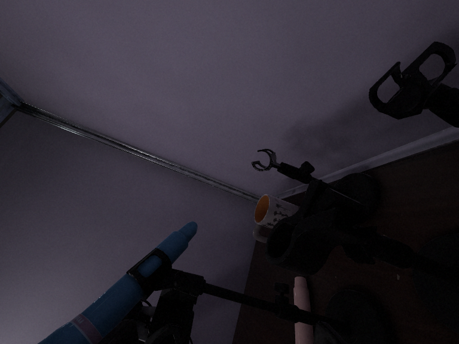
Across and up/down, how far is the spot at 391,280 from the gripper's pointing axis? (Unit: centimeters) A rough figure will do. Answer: 24 right, then 15 down
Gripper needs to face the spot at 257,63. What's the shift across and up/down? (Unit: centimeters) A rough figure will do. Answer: 4 right, then 17 up
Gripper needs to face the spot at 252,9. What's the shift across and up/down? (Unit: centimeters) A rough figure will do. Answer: 3 right, then 22 up
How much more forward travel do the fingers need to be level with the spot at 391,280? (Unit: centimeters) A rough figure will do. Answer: 18
